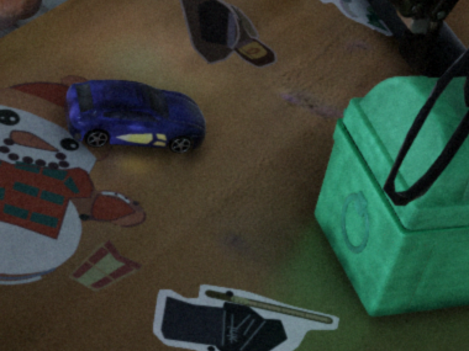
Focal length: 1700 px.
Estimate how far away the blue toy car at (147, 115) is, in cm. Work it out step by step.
Physical size ≈ 6.9 cm
Opposite edges: (64, 110), (205, 120)
Size in the image = √((205 − 64)² + (120 − 110)²) = 141 px
Distance from the camera = focal length × physical size / size in the image = 1700 × 6.9 / 141 = 83.2 cm
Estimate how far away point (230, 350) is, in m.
0.747
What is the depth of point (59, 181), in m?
0.791
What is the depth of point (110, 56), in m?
0.875
